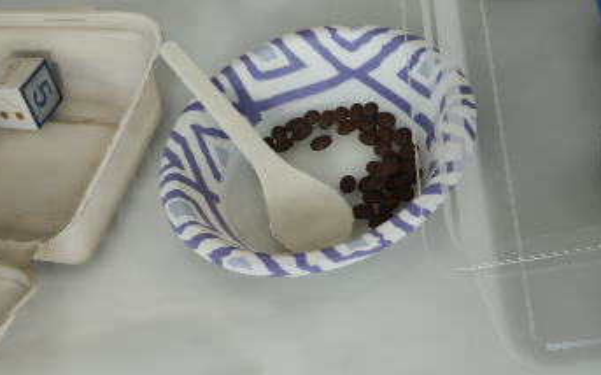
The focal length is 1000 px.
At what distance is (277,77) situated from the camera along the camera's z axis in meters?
0.520

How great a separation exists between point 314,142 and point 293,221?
0.161ft

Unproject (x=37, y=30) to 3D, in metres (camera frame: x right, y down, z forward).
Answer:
(-0.152, -0.091, 0.577)

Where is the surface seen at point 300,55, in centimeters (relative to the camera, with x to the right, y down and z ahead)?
(-0.1, -6.7, 51.6)

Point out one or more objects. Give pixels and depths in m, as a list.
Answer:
- cream spoon [328,223]: 0.479 m

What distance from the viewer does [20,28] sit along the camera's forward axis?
58.3 cm

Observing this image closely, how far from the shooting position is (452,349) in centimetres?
42.4

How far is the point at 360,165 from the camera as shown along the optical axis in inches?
19.59

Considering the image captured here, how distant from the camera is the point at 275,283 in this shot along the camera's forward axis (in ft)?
1.543

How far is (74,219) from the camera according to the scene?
1.543ft

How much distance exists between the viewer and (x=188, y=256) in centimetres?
49.5

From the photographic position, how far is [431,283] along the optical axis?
1.468 ft

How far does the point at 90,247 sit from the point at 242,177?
0.283 feet

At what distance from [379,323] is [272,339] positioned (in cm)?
4.9

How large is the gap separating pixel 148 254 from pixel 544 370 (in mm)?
204
